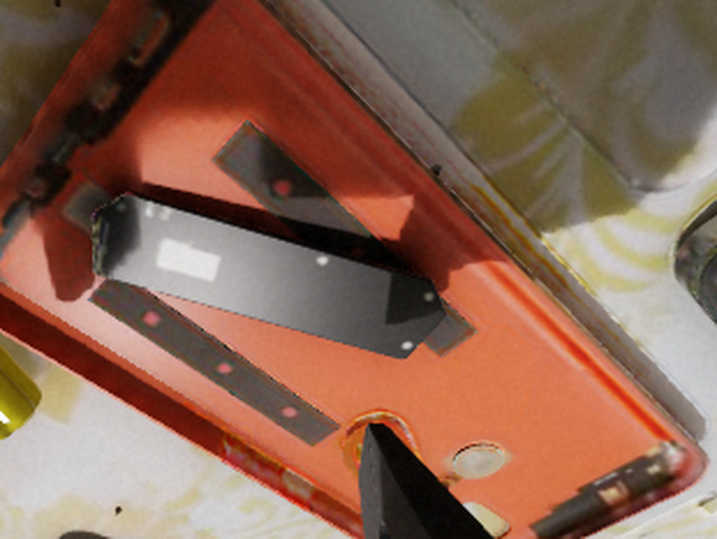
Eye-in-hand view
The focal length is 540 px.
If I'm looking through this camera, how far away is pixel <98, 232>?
93 mm
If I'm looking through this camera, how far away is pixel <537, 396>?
136 mm
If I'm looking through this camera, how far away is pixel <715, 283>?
117 mm
